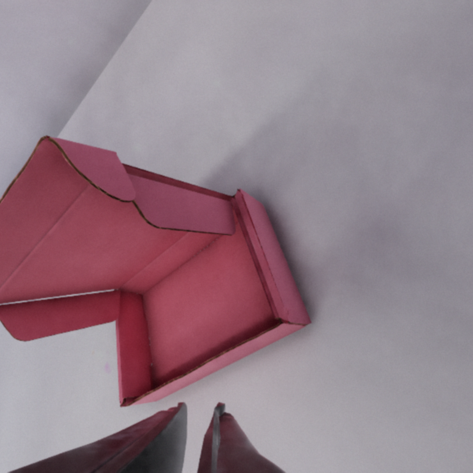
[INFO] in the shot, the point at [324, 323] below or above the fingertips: above
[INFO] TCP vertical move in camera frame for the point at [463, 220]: up
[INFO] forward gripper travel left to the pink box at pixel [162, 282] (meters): 0.14
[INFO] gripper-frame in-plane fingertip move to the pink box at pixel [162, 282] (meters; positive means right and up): -0.05, -0.04
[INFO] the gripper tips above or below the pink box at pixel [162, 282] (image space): below
